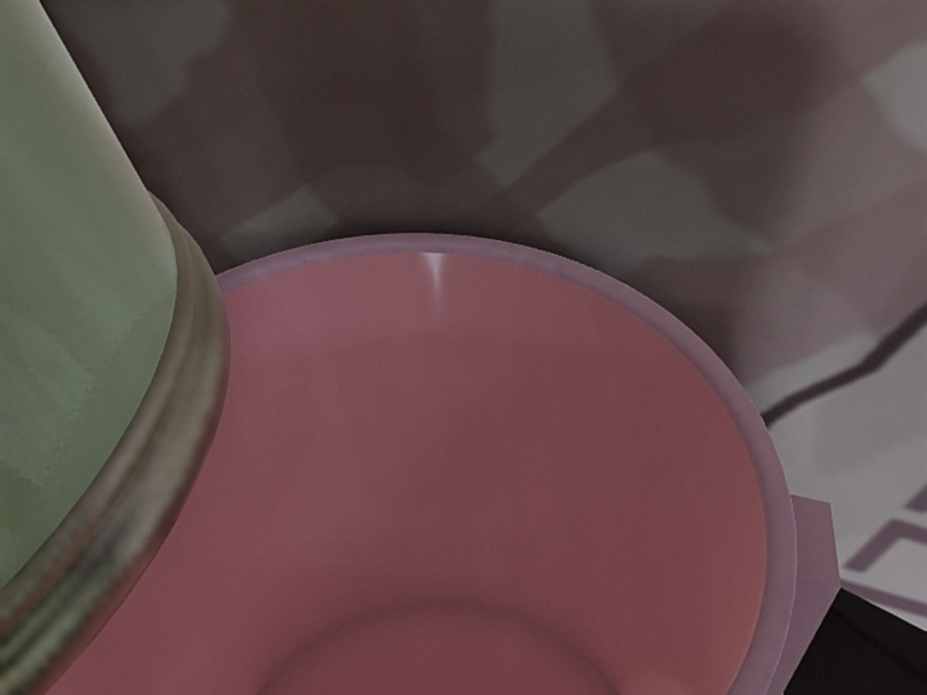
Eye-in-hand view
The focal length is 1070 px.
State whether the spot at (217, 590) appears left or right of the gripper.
Left

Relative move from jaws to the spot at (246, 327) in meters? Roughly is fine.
0.02 m left, 0.04 m up and 0.01 m forward

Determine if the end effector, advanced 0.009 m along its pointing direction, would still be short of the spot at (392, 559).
Yes

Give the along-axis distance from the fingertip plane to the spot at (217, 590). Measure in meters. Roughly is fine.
0.01 m

